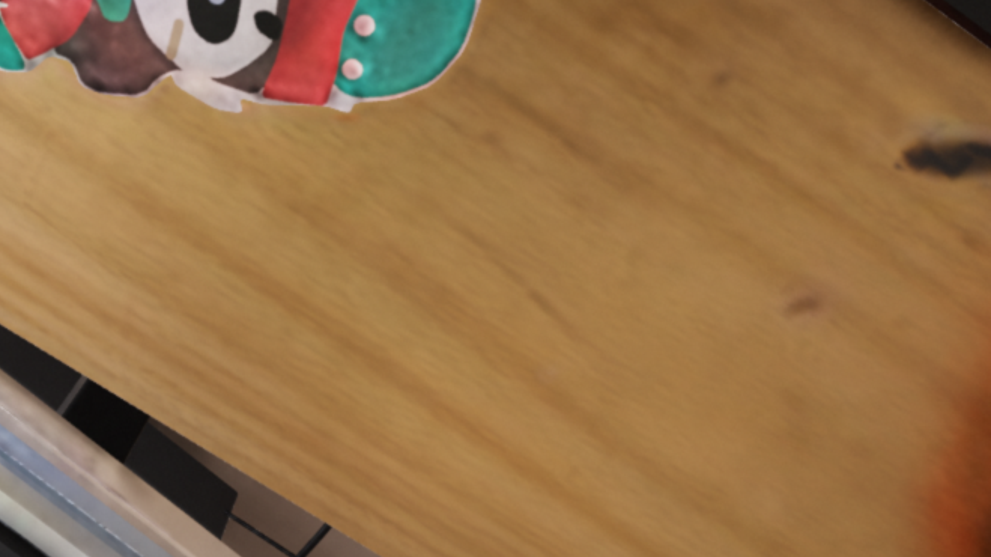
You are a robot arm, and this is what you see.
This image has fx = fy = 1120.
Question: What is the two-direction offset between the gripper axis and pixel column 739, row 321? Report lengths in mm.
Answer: right 100, down 80

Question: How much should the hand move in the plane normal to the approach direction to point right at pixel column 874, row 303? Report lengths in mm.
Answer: right 127, down 73

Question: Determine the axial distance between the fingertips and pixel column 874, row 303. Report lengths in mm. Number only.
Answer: 150

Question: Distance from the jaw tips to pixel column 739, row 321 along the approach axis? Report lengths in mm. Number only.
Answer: 154

